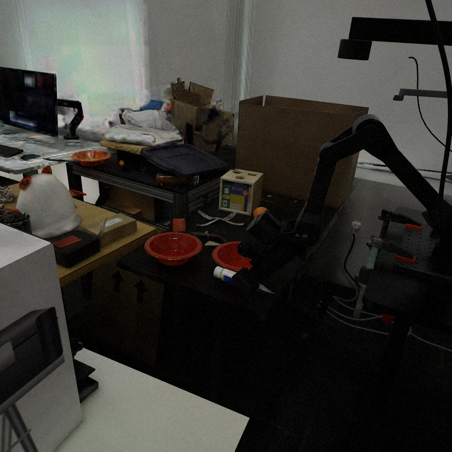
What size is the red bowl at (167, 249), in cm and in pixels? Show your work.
True span ~ 17.1 cm
Edge pixels: (144, 248), (201, 248)
Span in the image = 201 - 144 = 57 px
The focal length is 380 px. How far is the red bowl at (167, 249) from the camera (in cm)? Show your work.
Distance = focal length * true span / span in the image = 380 * 17.1 / 57 = 114.0 cm
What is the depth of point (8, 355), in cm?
56.4
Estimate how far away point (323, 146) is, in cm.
77.7
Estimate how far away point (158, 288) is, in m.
1.630
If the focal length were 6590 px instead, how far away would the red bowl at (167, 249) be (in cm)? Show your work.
Distance = focal length * true span / span in the image = 6590 * 17.1 / 57 = 1977.0 cm
